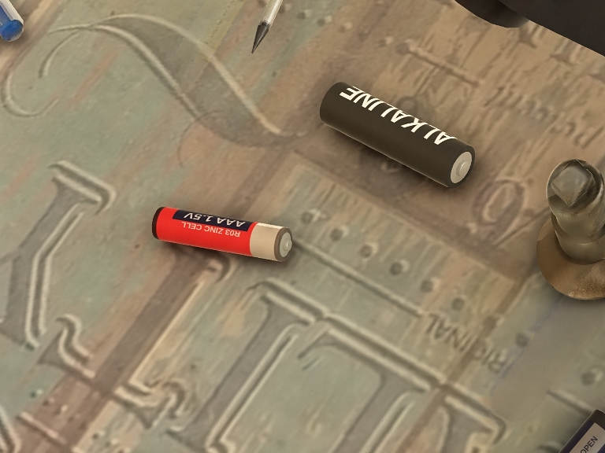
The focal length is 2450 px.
- the red battery located at [271, 244] observed depth: 721 mm
- point [540, 222] range from camera: 707 mm
- distance from camera to point [369, 381]: 702 mm
- camera depth of point [600, 79]: 721 mm
- lens-to-point [338, 23] distance: 761 mm
- dist the red battery located at [271, 244] to point [369, 381]: 52 mm
